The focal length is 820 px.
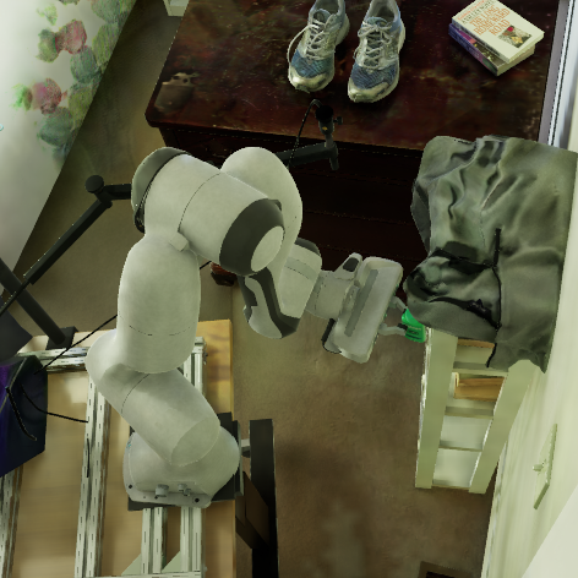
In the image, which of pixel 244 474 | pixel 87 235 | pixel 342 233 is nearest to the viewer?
pixel 244 474

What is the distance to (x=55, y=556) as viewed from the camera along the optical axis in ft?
5.001

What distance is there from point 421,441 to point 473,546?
447 millimetres

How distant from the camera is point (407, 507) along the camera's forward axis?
221.5 centimetres

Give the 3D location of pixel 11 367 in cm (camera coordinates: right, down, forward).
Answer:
(-51.9, 14.8, 152.9)

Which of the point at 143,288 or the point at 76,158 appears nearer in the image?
the point at 143,288

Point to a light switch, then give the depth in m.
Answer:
(543, 478), 1.013 m

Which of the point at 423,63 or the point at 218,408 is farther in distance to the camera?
the point at 423,63

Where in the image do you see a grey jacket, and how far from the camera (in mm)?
(499, 258), 1348 mm

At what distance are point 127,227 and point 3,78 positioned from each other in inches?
23.69

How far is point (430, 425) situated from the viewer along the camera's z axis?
5.877 ft

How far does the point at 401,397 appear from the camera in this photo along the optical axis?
7.781ft

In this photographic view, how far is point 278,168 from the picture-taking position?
3.706 feet

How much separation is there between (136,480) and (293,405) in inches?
38.39

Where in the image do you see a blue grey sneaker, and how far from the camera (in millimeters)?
(365,80), 1857 millimeters

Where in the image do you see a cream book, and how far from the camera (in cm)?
(486,17), 190.9 cm

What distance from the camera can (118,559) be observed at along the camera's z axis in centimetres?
150.6

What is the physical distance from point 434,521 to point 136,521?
0.960 m

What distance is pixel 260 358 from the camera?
8.190 feet

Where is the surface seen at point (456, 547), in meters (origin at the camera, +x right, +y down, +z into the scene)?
(0.442, 0.684, 2.146)

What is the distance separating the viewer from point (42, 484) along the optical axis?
1.597 m
